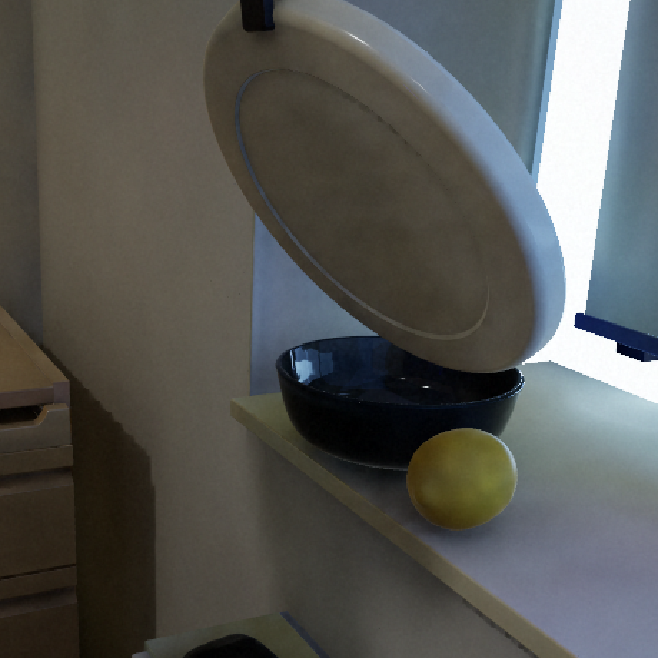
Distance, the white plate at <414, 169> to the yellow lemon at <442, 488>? About 21.0 centimetres apart.
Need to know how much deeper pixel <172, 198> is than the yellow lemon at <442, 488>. Close to 41.5 centimetres.
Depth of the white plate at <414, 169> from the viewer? Roughly 51.5 centimetres from the viewpoint.
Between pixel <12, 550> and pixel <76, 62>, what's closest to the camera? Pixel <12, 550> is closest.
